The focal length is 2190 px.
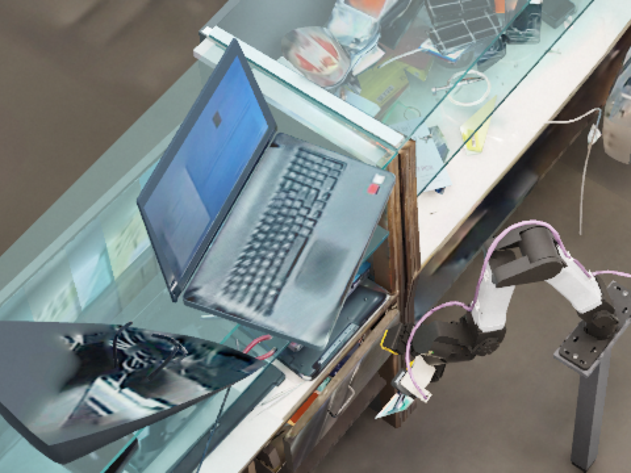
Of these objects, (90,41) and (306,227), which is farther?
(90,41)

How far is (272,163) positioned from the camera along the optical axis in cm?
397.7

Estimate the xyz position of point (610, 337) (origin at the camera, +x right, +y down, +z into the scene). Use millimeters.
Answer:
(578, 197, 4279)

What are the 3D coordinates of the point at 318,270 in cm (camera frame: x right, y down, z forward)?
(0.6, 5.9, 384.9)

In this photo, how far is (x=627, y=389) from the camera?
16.100 feet

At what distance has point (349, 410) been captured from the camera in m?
4.687

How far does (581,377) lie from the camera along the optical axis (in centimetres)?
447.1

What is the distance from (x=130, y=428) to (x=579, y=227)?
1783 millimetres

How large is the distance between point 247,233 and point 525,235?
51.2 centimetres

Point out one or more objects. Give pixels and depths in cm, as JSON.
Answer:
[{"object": "open laptop", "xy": [272, 262], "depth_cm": 386.2}]

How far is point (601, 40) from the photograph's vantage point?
4.679 meters

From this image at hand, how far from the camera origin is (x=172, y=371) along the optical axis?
12.280 ft

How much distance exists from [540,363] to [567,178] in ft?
1.670

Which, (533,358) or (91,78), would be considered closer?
(533,358)

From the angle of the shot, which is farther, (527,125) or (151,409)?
(527,125)

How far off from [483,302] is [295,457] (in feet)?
1.837

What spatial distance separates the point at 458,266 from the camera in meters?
4.761

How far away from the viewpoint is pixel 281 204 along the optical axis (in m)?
3.928
